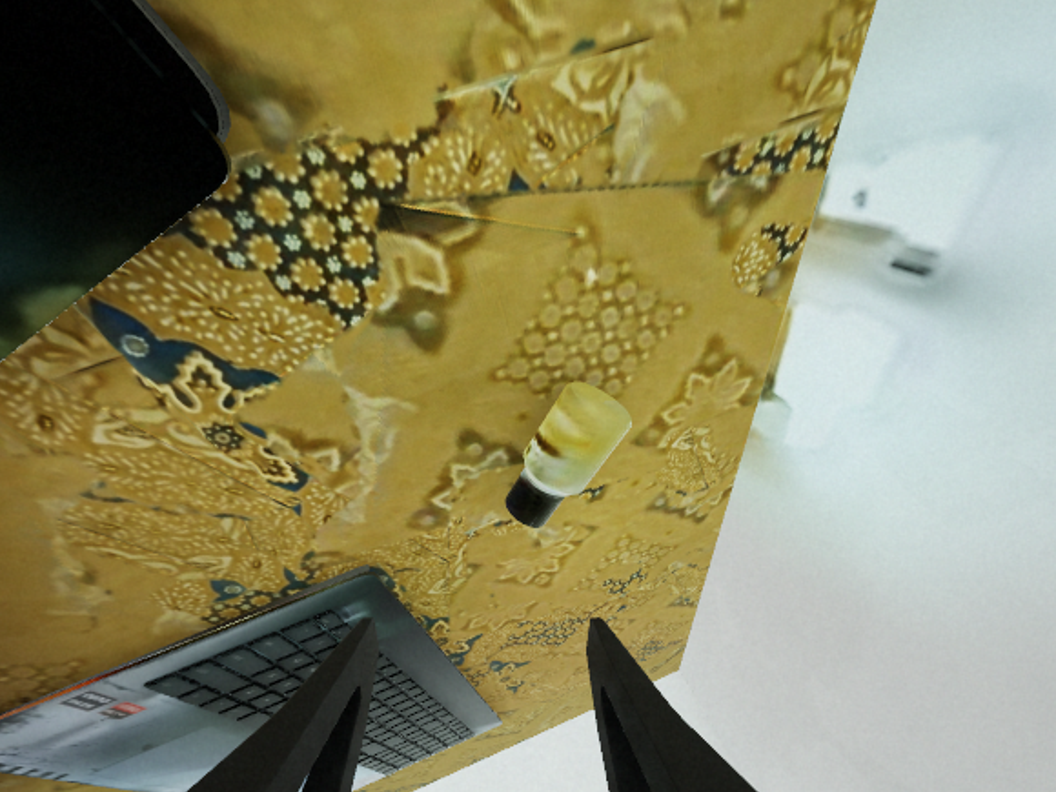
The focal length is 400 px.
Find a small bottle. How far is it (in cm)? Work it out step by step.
Pixel: (567, 472)
Endpoints: (534, 491), (607, 393)
Size in pixels = √((607 - 534)² + (491 - 393)²) = 122 px
Physical size ≈ 5.6 cm
Distance = focal length · physical size / size in pixels = 400 · 5.6 / 122 = 18.4 cm
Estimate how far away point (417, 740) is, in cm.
39.2
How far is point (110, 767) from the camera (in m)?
0.252
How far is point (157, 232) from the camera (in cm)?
9.2
